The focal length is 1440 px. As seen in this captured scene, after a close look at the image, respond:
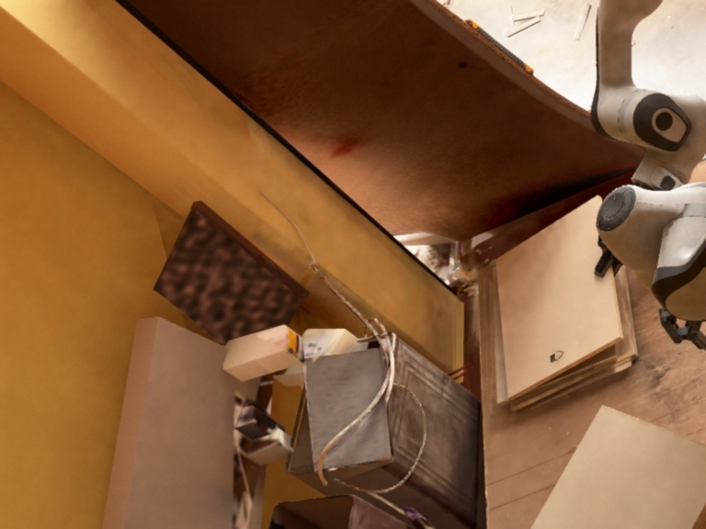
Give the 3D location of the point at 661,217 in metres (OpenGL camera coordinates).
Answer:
(0.396, 0.061, -1.850)

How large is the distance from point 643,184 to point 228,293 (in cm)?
74.9

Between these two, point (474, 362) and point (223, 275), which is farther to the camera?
point (474, 362)

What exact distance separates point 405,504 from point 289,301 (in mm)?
422

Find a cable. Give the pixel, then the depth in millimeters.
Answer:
(322, 476), 2402 millimeters

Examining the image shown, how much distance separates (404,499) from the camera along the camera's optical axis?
8.236ft

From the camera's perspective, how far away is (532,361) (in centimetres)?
253.7

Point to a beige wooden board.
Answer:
(542, 322)

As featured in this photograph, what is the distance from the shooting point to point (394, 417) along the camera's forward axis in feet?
8.079

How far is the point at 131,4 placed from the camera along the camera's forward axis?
251.7cm

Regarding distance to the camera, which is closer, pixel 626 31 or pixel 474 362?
pixel 626 31

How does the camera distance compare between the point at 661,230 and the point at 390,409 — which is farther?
the point at 390,409

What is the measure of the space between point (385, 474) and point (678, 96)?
818 millimetres

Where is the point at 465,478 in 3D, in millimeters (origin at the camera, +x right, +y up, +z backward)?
(201, -384, -2574)

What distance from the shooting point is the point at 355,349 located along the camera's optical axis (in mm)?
2574

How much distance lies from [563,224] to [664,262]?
0.824m

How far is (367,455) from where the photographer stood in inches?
93.89

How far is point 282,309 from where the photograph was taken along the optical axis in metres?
2.622

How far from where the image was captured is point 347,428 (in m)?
2.379
